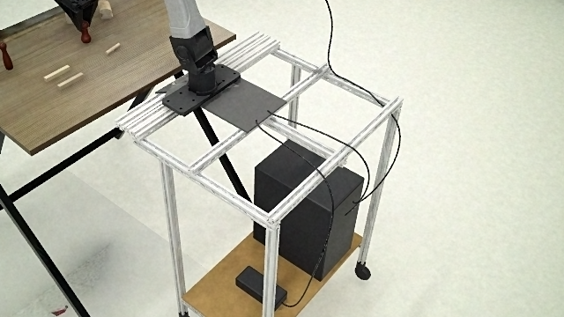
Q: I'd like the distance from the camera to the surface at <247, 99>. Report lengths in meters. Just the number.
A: 1.42
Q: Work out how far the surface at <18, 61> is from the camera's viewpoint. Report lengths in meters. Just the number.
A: 1.49
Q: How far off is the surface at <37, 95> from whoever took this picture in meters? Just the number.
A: 1.39
